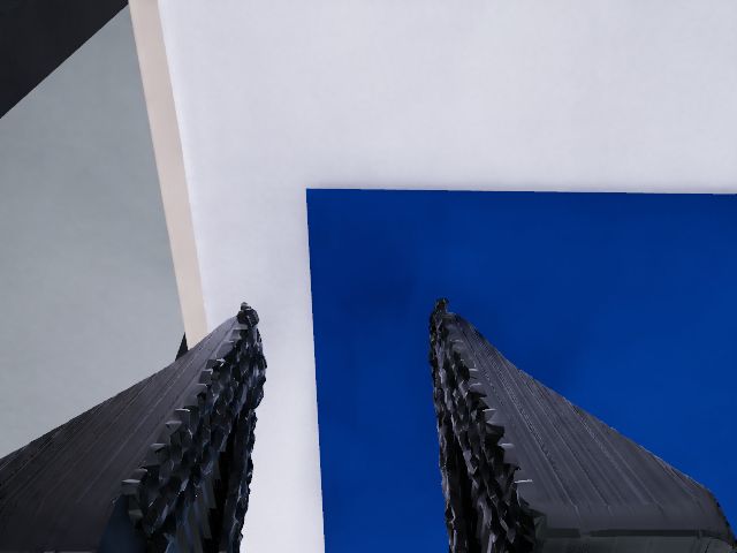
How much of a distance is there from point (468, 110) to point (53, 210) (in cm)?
89.1

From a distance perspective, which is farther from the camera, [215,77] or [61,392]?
[61,392]

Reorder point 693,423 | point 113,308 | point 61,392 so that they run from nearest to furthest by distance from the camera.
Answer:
point 693,423, point 113,308, point 61,392

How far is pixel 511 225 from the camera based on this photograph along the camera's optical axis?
0.147 meters

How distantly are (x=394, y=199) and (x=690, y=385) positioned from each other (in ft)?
0.276

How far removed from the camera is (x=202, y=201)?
0.150m

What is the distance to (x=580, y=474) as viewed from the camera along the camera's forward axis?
79mm

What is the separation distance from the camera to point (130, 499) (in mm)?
78

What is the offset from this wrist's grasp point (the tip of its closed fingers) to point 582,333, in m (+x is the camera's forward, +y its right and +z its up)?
(0.011, 0.052, -0.001)

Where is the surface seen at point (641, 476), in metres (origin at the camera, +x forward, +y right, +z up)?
(0.079, 0.030, -0.022)

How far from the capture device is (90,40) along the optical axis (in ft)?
2.634

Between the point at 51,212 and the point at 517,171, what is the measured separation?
893 mm

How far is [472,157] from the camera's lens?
144mm

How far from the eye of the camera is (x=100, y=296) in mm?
998

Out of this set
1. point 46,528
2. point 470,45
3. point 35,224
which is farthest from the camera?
point 35,224

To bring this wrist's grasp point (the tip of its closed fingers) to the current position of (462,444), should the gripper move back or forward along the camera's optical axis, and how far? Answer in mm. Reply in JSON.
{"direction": "back", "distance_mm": 39}

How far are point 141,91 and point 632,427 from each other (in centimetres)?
77.4

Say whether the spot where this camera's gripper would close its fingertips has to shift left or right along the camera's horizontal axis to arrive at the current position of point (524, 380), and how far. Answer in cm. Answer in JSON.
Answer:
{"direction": "right", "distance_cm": 2.7}

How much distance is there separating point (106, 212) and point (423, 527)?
817mm

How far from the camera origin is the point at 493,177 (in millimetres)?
146

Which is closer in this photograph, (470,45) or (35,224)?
(470,45)

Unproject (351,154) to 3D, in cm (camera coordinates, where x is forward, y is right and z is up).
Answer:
(14.4, -0.3, 2.4)

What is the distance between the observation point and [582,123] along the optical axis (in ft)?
0.459

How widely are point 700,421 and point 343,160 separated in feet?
0.353

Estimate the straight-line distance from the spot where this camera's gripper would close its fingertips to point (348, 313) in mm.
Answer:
10

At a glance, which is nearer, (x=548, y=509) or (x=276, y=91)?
(x=548, y=509)

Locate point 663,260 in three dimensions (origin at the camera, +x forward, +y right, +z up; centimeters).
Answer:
(15.0, 6.1, 0.3)
